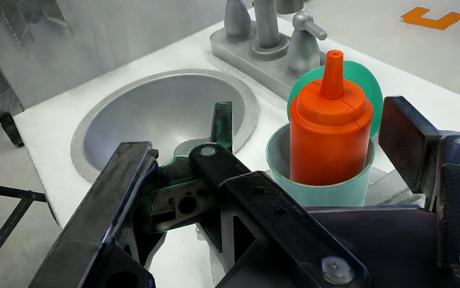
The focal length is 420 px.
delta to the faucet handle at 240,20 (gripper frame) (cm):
left: 1.9 / down: 1.8 / forward: 26.0
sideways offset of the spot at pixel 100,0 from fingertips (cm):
left: 15.7
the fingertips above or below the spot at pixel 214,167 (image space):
above
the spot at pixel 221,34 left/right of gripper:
left
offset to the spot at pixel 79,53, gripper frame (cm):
left: 18.2 / down: 5.1 / forward: 26.1
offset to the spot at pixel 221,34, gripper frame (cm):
left: 3.8 / down: 3.8 / forward: 28.3
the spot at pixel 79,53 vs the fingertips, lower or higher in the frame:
higher
